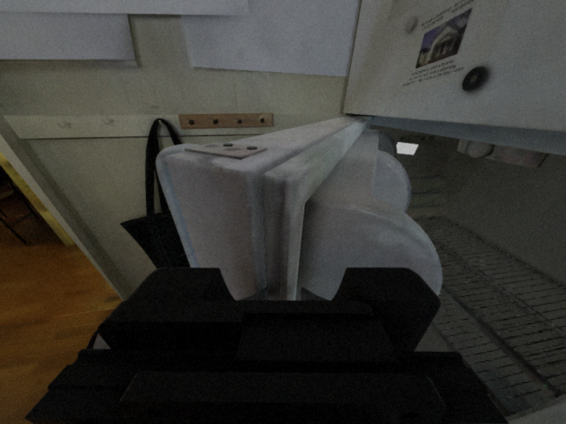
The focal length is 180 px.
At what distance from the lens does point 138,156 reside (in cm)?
64.6

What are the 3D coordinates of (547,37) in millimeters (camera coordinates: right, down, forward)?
(291, -193, 195)

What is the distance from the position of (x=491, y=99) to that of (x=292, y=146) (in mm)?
308

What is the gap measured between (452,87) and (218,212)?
416 mm

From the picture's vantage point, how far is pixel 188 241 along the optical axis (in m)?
0.200

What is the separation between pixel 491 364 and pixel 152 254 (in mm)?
1399

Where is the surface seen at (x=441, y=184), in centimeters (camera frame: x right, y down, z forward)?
(72.1, -12.6, 80.7)

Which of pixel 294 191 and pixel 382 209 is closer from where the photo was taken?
pixel 294 191

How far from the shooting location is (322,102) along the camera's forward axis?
2.156ft

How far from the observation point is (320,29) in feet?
1.792

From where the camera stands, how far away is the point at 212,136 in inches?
25.73

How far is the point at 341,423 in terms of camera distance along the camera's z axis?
0.096 feet

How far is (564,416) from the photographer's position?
253 mm

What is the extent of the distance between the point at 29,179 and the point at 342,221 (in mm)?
1025

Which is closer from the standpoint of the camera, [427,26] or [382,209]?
[382,209]

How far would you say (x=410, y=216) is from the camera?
880mm

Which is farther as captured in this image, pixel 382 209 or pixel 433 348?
pixel 433 348
